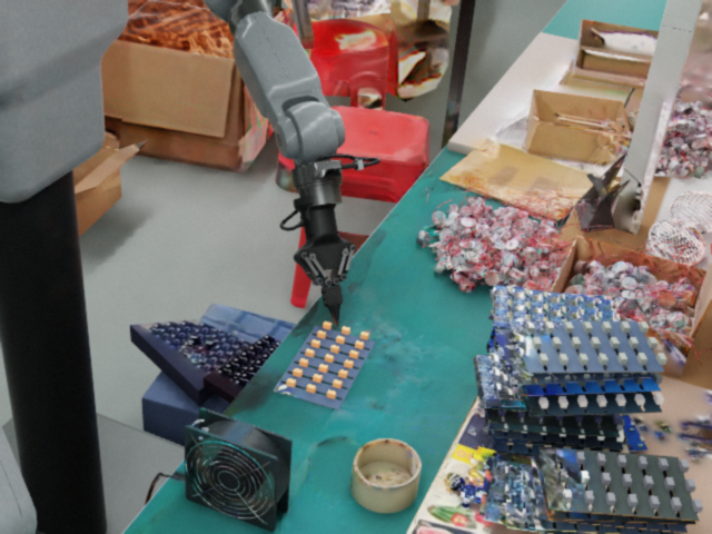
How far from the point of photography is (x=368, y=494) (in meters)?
1.182

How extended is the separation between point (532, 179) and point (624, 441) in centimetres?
76.3

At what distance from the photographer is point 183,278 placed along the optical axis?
9.369 ft

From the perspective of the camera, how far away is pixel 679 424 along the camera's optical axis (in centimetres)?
133.6

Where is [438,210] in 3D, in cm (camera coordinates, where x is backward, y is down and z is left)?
(-181.2, -10.4, -15.3)

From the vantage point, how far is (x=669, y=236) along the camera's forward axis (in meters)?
1.739

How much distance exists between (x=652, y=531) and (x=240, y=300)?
183.1 centimetres

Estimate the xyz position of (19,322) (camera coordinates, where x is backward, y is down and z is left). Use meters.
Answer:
(-1.414, 0.080, 0.486)

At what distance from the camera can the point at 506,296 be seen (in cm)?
135.3

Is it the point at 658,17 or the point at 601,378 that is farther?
the point at 658,17

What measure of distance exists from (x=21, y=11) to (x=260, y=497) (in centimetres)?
61.7

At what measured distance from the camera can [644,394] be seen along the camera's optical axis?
3.901 ft

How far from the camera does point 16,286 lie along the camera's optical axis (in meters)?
1.379

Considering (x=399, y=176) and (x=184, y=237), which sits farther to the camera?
(x=184, y=237)

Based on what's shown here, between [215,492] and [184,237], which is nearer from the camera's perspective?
[215,492]

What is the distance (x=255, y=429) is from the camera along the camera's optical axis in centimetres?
113.1

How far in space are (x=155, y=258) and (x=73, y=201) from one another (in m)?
1.570
